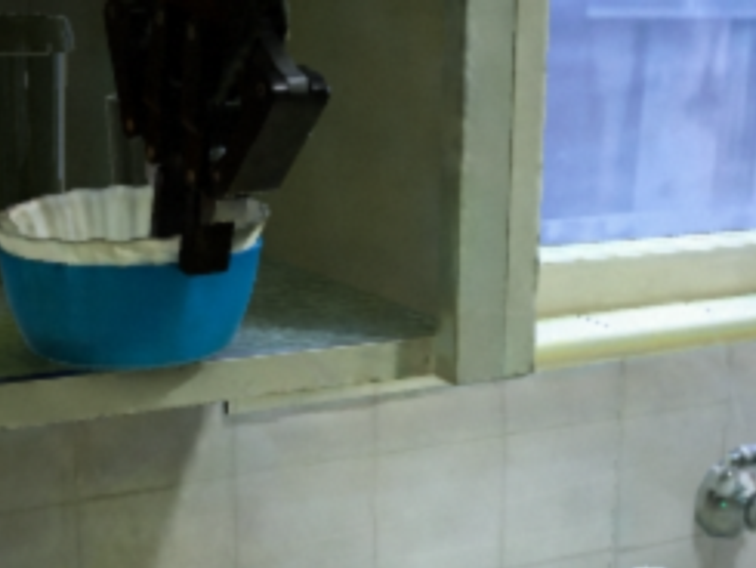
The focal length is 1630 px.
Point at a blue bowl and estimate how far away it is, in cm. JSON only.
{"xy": [158, 297], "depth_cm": 70.0}
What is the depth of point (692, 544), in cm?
134.6
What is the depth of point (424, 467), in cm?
118.9
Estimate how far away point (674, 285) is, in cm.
134.3
